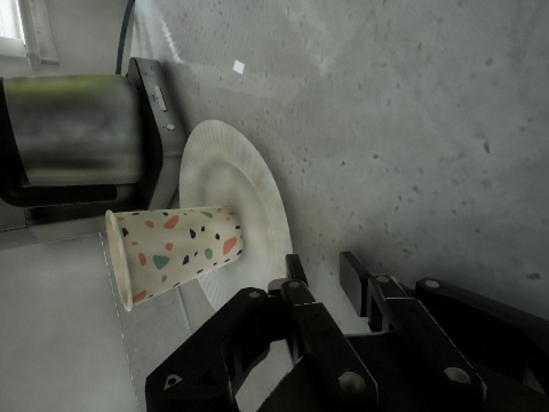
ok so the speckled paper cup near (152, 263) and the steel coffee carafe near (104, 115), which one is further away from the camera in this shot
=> steel coffee carafe
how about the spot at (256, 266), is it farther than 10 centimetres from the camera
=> Yep
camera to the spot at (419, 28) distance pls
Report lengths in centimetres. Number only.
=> 12.3
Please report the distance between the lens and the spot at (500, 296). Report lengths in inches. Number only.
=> 4.6
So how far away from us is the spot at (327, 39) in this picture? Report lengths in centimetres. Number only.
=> 16.1
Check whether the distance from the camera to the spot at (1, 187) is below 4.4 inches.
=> Nope
